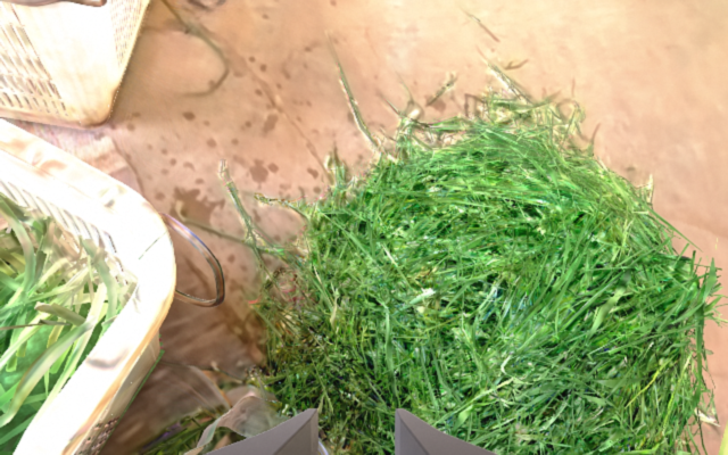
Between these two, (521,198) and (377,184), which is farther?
(377,184)

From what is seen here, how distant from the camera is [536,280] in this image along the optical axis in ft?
1.856

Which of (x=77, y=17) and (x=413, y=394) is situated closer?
(x=77, y=17)

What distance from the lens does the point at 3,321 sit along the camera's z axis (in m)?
0.325

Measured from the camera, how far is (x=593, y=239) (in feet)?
1.879

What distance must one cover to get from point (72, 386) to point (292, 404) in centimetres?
39.7

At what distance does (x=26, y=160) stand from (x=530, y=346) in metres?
0.573

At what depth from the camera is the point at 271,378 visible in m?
0.589

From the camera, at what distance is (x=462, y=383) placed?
0.569m

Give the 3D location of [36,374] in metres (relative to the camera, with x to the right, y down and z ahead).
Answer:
(-0.175, 0.079, 0.219)

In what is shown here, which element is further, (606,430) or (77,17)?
(606,430)

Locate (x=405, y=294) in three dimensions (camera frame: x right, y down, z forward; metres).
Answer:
(0.062, 0.100, 0.612)

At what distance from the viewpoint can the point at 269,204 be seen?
70.2cm

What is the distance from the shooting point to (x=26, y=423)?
320mm

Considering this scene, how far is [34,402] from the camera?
330mm

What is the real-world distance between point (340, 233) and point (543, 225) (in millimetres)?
331

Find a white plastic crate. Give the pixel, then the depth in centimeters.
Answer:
(133,353), 24.1 centimeters
